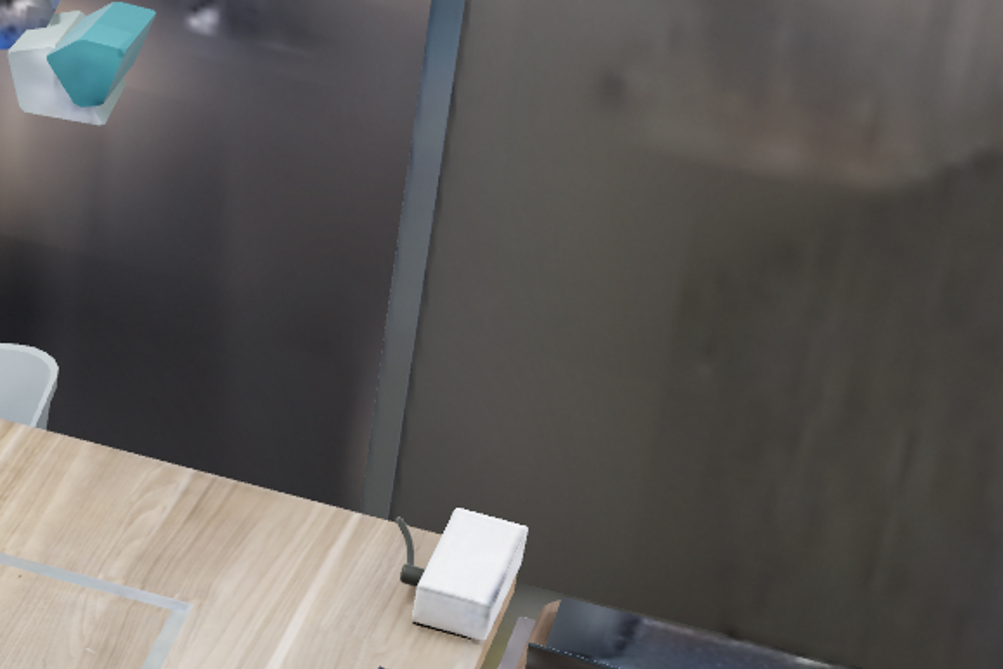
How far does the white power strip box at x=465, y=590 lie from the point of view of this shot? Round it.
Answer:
about 3.6 meters
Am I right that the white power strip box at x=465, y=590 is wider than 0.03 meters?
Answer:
yep
